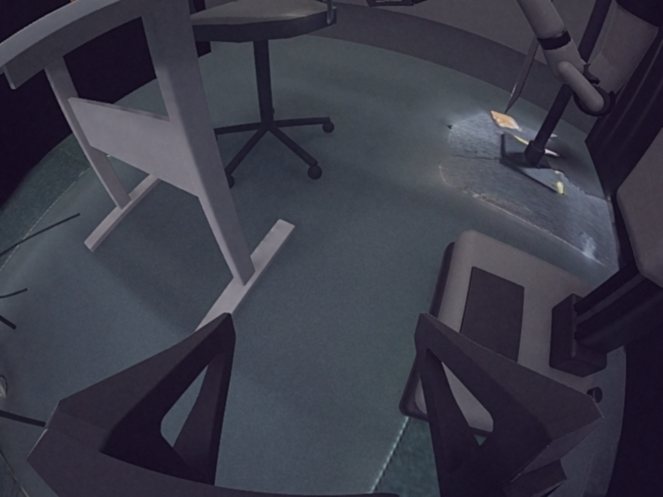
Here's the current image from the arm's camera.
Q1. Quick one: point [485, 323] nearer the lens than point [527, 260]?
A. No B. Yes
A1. B.

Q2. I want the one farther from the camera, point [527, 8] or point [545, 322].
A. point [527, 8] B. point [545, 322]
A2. B.

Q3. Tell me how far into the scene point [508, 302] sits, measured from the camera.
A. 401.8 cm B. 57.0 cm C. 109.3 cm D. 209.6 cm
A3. B.

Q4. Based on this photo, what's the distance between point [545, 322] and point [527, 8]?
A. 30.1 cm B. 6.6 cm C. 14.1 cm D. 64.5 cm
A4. D.

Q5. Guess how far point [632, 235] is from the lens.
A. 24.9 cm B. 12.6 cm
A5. A.

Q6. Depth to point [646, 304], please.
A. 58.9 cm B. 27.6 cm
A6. B.

